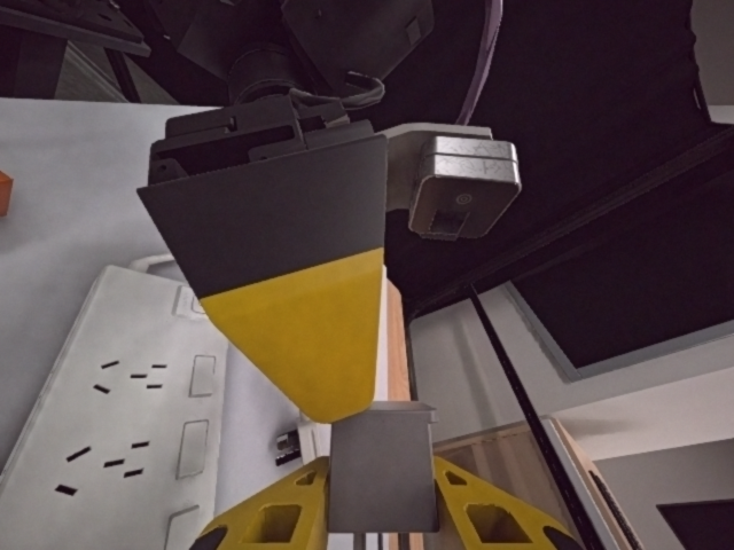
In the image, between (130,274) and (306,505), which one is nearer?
(306,505)

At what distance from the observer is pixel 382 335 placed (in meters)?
0.453

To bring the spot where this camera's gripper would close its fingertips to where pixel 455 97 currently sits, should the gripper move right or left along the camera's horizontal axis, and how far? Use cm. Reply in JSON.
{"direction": "right", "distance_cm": 45.4}

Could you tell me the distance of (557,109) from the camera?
1.191 meters

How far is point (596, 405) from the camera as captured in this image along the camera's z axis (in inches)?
37.44

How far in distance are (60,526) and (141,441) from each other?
0.114ft

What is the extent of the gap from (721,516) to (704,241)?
1057mm

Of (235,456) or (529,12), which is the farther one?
(529,12)

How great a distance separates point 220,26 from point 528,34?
5.104ft

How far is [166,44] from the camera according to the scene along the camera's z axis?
3.769ft

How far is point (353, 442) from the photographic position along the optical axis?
0.239ft

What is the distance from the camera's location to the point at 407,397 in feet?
1.468

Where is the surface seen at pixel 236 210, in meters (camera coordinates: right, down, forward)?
(-0.028, -0.014, 0.050)

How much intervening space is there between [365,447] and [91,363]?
0.168 metres

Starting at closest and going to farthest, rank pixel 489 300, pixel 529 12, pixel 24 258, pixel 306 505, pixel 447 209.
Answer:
pixel 306 505 < pixel 447 209 < pixel 24 258 < pixel 529 12 < pixel 489 300

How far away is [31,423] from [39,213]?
15.0cm

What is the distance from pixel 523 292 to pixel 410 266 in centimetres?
76.9

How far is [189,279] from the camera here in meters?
0.044

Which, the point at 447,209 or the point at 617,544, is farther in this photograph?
the point at 617,544

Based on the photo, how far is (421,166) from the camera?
10.1 cm

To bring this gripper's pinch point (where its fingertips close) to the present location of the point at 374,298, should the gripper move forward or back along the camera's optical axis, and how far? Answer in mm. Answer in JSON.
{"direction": "back", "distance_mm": 37}

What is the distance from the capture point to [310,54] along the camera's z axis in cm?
11.5

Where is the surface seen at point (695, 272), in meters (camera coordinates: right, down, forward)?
(1.386, -0.012, 0.983)

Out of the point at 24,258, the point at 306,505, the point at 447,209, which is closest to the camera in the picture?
the point at 306,505

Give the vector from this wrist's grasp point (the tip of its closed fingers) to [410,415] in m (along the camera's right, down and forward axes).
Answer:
(0.010, -0.024, -0.008)

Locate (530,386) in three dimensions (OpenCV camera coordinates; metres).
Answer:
(0.787, 0.538, 1.122)

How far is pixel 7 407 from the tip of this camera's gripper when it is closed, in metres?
0.194
